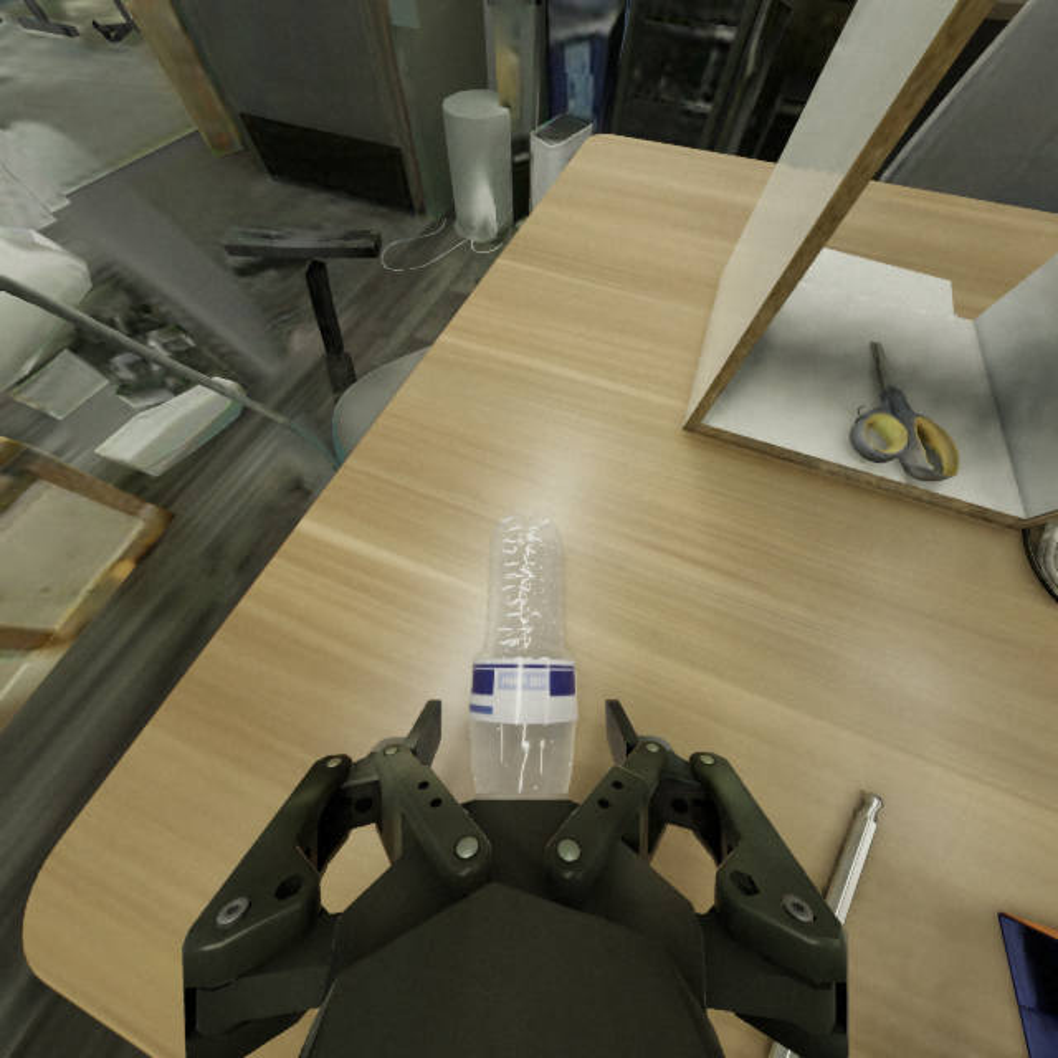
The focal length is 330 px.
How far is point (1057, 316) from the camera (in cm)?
32.1
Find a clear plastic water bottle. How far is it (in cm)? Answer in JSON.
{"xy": [538, 696], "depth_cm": 18.1}
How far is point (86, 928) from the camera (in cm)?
18.8
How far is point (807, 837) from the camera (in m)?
0.211
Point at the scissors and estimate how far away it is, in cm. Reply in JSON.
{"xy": [905, 442], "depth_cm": 30.1}
